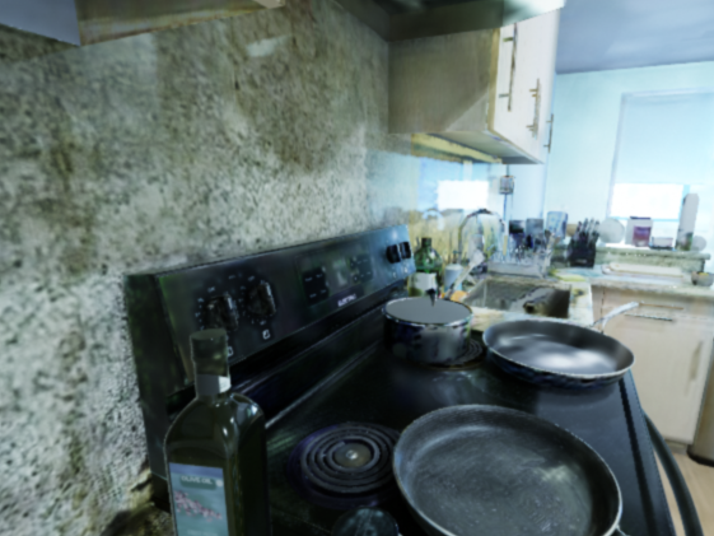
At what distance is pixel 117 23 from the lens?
0.444 meters

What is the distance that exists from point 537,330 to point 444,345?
0.310 metres

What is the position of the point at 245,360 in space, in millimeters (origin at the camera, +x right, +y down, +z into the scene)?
(-168, 145, 644)

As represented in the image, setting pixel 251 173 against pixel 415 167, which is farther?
pixel 415 167

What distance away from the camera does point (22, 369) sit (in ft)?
1.506

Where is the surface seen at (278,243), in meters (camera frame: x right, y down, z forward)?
(-0.143, -0.045, 0.786)

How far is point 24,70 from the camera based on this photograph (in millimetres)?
441

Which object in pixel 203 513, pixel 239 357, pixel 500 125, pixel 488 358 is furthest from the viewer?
pixel 500 125

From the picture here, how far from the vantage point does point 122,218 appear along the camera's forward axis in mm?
534

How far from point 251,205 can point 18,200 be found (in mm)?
319

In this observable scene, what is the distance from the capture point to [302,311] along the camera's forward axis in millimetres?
706

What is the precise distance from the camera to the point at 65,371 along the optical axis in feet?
1.621

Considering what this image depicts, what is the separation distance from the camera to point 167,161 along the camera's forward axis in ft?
1.898

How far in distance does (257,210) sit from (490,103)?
0.648m

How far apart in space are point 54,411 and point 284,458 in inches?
11.21

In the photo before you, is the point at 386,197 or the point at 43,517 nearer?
the point at 43,517

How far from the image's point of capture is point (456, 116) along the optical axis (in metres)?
1.036
